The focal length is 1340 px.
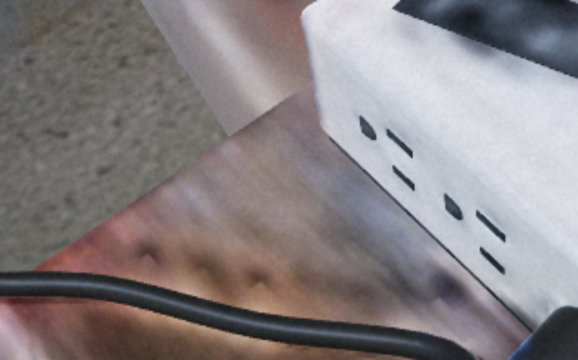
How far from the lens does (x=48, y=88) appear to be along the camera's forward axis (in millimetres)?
1570

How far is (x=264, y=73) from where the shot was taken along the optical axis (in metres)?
0.564

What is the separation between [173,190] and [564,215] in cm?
11.4

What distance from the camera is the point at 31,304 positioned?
1.074 ft

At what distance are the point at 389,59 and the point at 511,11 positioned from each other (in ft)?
0.093

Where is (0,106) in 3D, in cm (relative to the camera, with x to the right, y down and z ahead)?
(-34.1, -8.7, 156.5)

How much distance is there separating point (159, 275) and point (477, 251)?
0.260 ft

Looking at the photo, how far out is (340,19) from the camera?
0.991ft

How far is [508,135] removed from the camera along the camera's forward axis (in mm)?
275

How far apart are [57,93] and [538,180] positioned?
133.8cm

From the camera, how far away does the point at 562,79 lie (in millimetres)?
282

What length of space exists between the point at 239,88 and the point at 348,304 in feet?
1.012

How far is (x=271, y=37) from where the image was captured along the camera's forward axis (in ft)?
1.711

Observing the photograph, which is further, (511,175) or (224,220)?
(224,220)

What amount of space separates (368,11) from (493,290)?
6.8 cm

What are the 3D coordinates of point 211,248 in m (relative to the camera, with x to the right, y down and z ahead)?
(-0.019, 0.017, 0.329)

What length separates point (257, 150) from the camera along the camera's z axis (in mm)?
345

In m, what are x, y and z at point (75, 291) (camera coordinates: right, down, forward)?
(-0.051, 0.027, 0.320)

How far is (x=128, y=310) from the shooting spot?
32.2 cm
